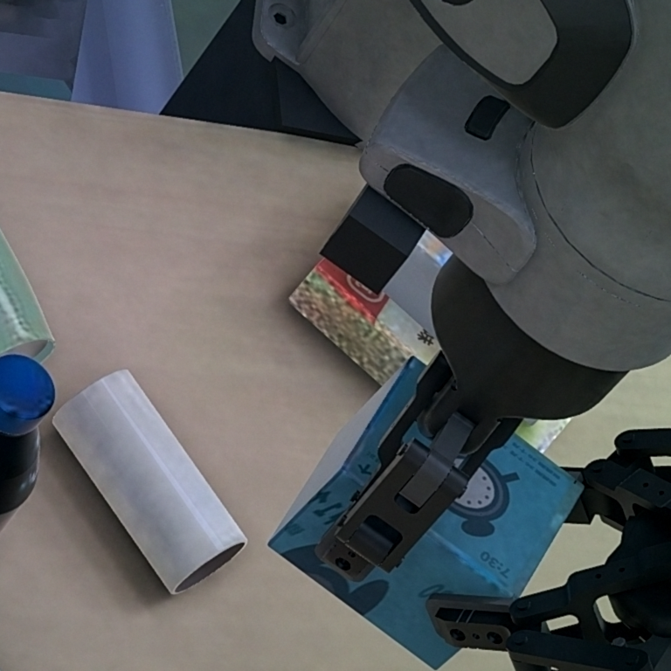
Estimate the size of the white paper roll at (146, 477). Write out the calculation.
True size ≈ 10.9 cm
Edge pixels: (84, 387), (213, 573)
Size in pixels = √((213 − 84)² + (573 − 387)²) = 226 px
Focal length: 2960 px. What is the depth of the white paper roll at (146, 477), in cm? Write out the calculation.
Distance from the camera = focal length × true size / size in pixels = 2960 × 10.9 / 226 = 142.8 cm
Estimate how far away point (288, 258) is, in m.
1.531
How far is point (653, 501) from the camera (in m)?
1.121
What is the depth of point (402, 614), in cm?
115.0
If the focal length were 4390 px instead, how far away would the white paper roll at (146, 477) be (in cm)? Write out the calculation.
Distance from the camera = focal length × true size / size in pixels = 4390 × 10.9 / 226 = 211.7 cm
